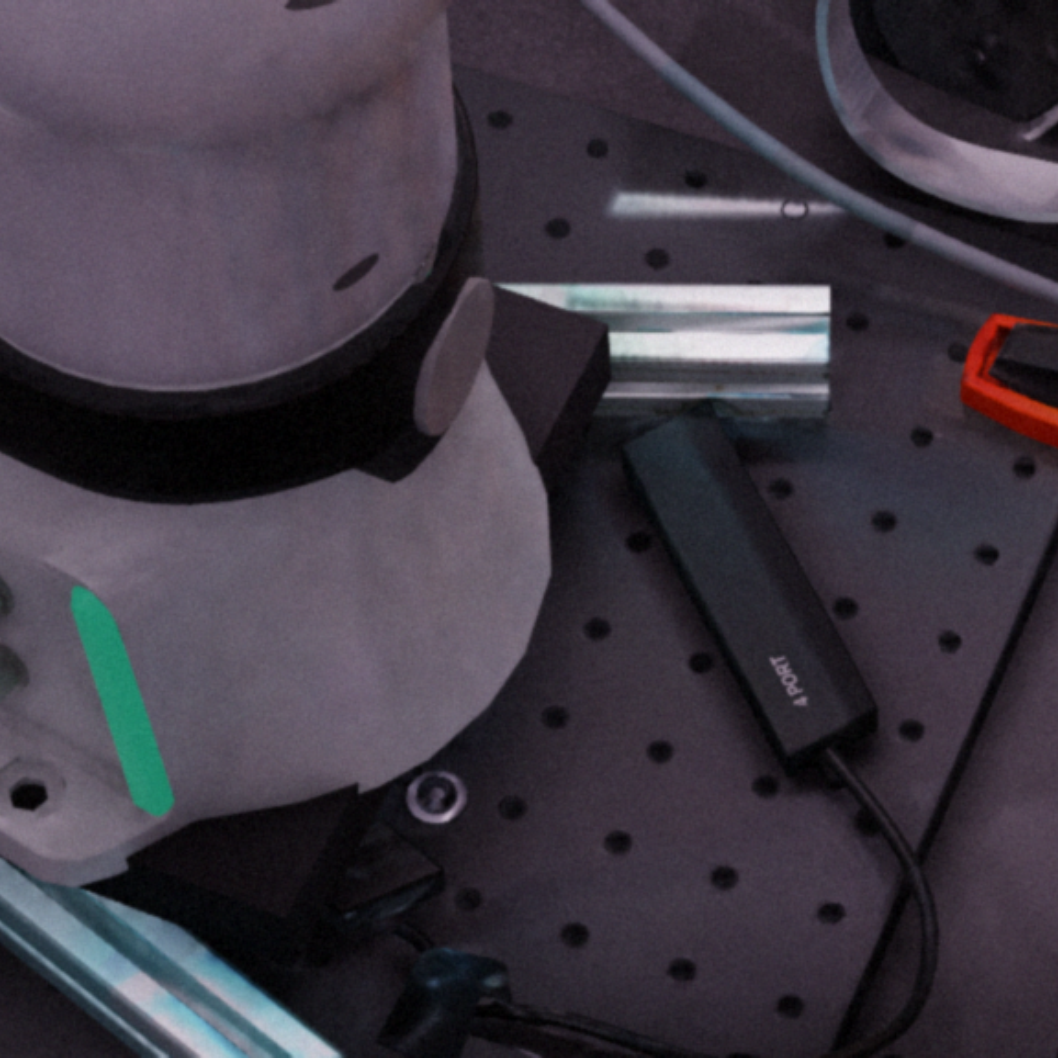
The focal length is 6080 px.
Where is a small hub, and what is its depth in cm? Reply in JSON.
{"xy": [794, 695], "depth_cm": 136.5}
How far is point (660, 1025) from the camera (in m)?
1.331
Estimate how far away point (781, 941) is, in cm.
134.2
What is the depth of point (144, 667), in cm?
126.5
